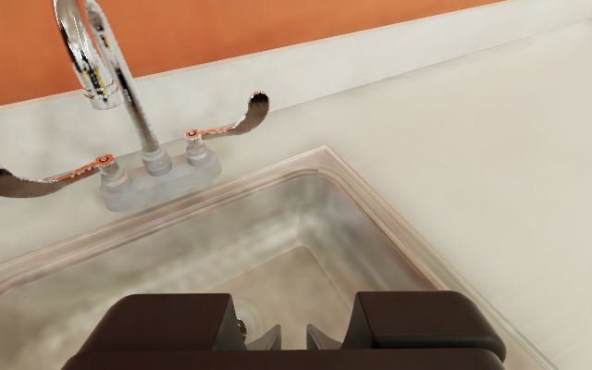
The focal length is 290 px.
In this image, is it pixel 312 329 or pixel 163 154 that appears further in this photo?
pixel 163 154

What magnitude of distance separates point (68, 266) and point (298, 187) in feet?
0.956

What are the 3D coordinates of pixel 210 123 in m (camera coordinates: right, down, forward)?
(-0.141, -0.101, 0.476)

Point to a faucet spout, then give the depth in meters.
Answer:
[77,38], 0.187 meters

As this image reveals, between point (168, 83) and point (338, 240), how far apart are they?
33.3 centimetres

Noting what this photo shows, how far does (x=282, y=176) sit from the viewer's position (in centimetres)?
40.6

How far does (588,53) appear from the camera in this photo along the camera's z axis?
0.730 metres

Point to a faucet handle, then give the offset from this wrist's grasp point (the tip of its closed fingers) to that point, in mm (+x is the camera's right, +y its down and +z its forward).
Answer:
(103,164), offset (-217, -100, 177)

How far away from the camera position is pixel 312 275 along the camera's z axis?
1.398 feet

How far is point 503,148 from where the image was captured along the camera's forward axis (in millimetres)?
461

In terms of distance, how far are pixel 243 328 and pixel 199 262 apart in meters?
0.111

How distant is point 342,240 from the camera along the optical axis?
0.435 meters

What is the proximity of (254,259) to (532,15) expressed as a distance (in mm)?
922

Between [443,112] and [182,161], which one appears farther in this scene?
[443,112]

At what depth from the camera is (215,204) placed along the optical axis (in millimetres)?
372

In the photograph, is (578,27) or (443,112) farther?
(578,27)

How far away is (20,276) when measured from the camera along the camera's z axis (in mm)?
299

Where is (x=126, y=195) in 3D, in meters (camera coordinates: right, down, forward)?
(-0.207, 0.013, 0.353)

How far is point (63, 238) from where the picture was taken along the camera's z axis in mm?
335
